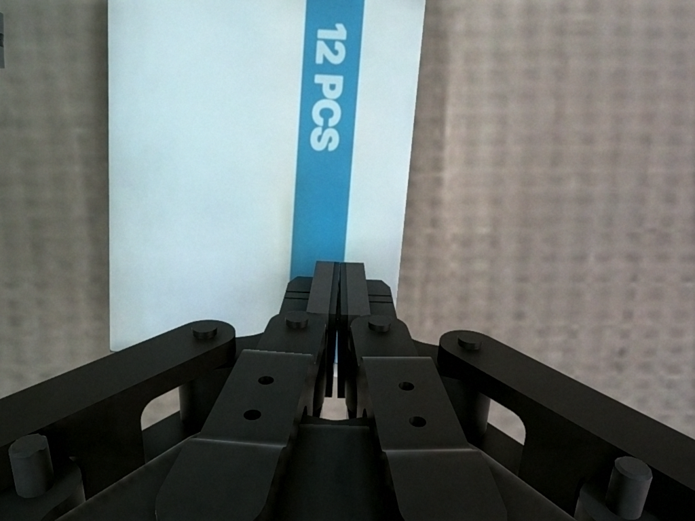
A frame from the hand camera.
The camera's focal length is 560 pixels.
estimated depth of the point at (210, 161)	178 mm
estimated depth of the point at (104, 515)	69 mm
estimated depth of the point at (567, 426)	90 mm
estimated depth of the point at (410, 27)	171 mm
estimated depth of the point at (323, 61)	173 mm
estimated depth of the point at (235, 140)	177 mm
